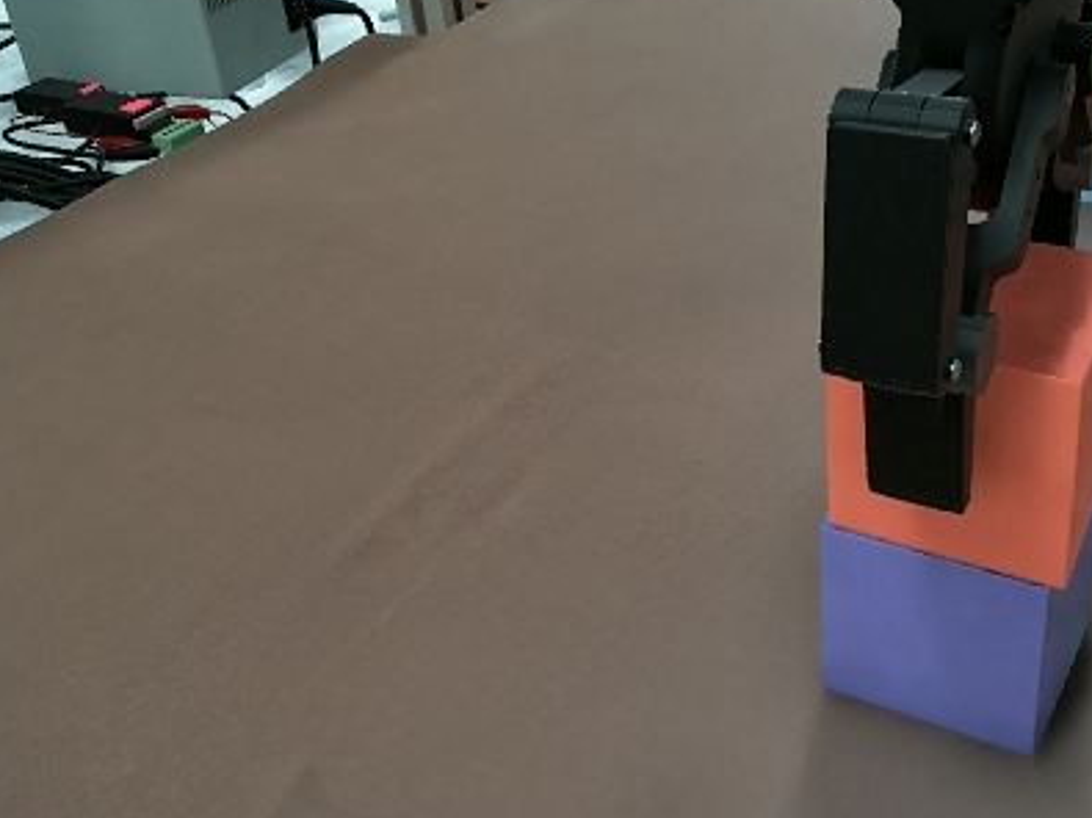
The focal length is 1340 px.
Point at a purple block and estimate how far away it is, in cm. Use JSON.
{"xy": [1010, 661], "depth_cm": 34.1}
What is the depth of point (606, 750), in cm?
37.1
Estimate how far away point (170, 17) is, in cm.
84.8
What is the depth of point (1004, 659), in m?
0.341
